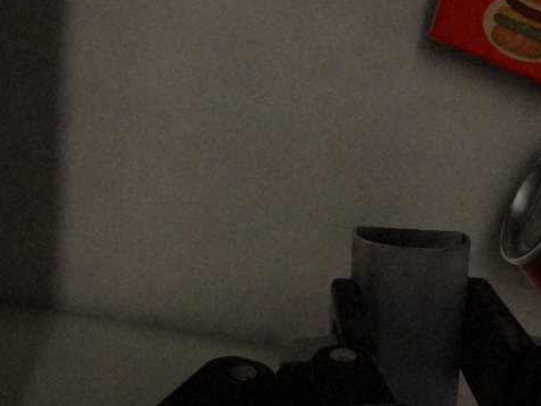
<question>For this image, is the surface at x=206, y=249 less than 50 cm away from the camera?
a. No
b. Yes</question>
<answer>b. Yes</answer>
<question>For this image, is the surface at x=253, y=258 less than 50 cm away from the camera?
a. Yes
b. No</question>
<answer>a. Yes</answer>
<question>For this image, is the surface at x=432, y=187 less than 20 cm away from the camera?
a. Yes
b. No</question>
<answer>b. No</answer>
